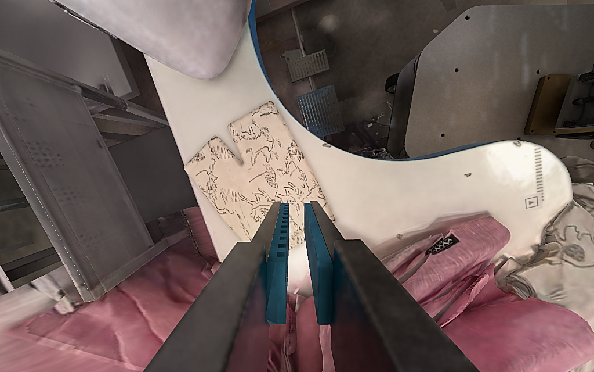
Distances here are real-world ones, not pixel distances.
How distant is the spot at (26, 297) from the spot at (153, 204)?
About 451 mm.

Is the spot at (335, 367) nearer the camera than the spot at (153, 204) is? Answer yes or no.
Yes.

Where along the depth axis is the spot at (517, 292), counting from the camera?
Around 257 mm.

